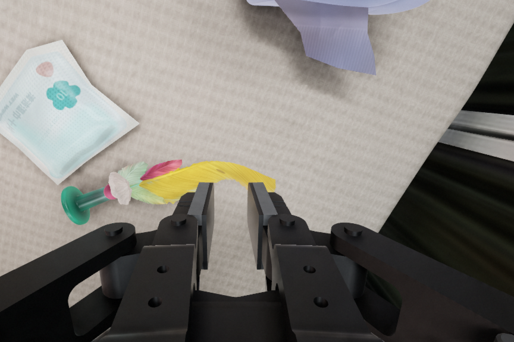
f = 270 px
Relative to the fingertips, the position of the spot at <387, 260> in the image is lower.
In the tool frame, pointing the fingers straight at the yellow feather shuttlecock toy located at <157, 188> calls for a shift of 6.5 centimeters left and 3.6 centimeters down.
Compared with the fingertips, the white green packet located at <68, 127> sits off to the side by 13.5 centimeters left.
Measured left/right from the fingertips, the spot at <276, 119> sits 4.2 centimeters right.
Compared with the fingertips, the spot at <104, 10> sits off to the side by 9.9 centimeters left.
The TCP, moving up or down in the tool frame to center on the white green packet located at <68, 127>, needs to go 2.0 centimeters up.
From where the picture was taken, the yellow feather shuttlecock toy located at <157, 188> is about 25.0 centimeters away.
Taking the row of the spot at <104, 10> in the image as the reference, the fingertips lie below it.
